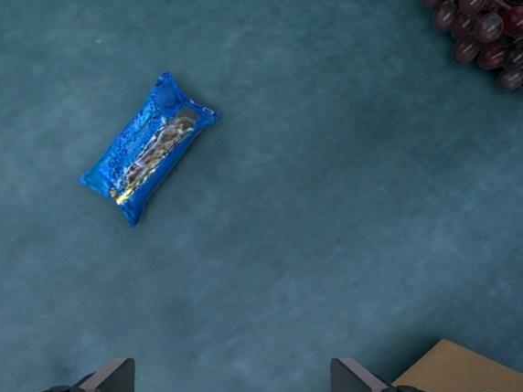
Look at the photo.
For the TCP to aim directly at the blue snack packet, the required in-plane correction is 0.067 m left and 0.135 m up.
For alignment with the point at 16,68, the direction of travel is left.
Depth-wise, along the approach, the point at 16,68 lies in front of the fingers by 0.199 m.
